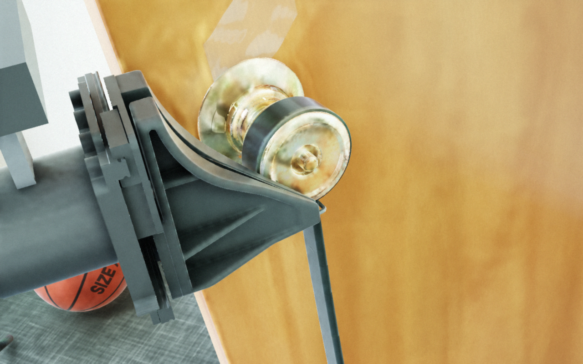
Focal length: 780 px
Question: Find the depth of pixel (132, 347).
Answer: 1.60 metres.

Question: So how far away from us is pixel (506, 297) in this picture?
Answer: 0.66 metres.

Question: Which is closer: pixel (217, 90), pixel (89, 336)?
Answer: Pixel (217, 90).

Question: What distance is pixel (43, 23) from the camera at?
Answer: 1.55 metres.

Question: For this image, determine the depth of pixel (168, 292).
Answer: 1.71 metres.

Question: How far off is pixel (190, 361) from whoever took this picture?
Answer: 1.54 metres.

